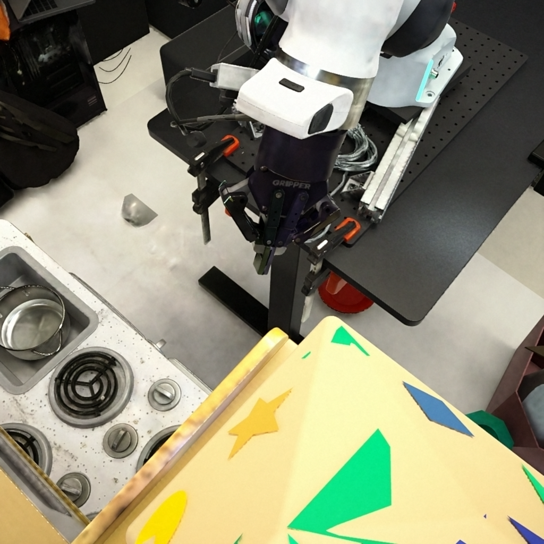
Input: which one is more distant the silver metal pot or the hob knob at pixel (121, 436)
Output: The silver metal pot
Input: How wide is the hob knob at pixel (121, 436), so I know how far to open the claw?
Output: 4 centimetres
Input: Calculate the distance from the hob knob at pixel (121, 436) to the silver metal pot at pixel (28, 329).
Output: 31 centimetres
